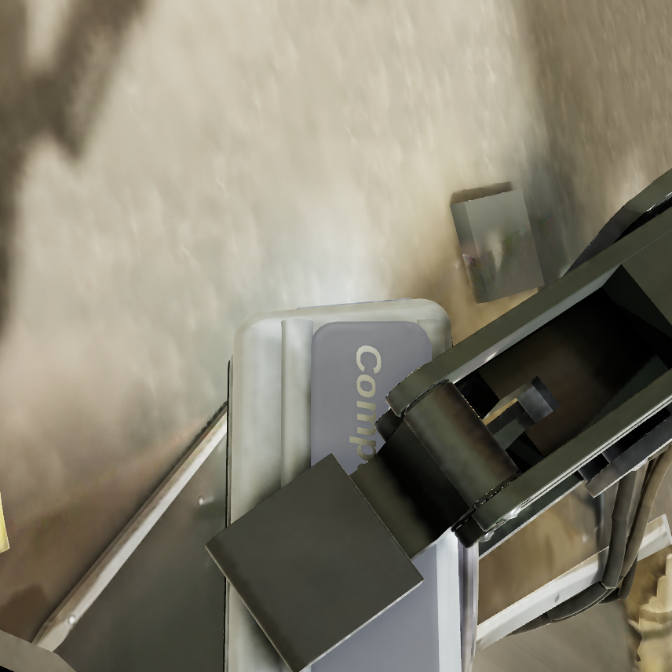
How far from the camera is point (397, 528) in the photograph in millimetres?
135

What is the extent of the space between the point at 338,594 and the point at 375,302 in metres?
0.039

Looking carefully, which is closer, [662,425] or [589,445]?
[589,445]

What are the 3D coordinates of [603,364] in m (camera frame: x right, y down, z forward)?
(0.031, 0.003, 0.140)

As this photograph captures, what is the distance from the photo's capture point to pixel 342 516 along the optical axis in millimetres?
135

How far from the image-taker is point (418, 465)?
130mm

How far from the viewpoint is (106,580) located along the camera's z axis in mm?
339

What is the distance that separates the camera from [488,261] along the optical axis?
1.864 feet

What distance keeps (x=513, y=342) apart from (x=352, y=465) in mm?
25

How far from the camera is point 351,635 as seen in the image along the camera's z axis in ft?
0.450

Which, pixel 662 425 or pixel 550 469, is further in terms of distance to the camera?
pixel 662 425

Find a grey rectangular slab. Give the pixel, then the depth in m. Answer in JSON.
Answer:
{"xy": [491, 227], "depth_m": 0.576}

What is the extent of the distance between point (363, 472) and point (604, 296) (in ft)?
0.120

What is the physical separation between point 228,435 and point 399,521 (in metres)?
0.027

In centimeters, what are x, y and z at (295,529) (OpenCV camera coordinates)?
(-0.5, 2.2, 13.4)

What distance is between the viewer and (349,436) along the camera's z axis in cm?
14.4

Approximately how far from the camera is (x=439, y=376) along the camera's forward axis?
0.412ft
